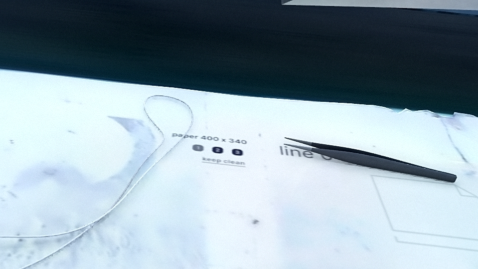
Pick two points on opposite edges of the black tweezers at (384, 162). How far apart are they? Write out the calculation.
True size ≈ 10.5 cm
Opposite edges: (312, 146), (456, 179)
Size in the image = √((456 − 312)² + (179 − 146)²) = 148 px
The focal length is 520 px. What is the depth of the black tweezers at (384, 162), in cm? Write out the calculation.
Depth = focal length × true size ÷ size in the image = 520 × 10.5 ÷ 148 = 36.9 cm
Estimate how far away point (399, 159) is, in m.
0.40
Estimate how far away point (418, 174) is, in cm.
38.3
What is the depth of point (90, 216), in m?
0.32
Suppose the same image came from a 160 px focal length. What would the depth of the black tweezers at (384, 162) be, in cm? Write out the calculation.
Depth = focal length × true size ÷ size in the image = 160 × 10.5 ÷ 148 = 11.4 cm
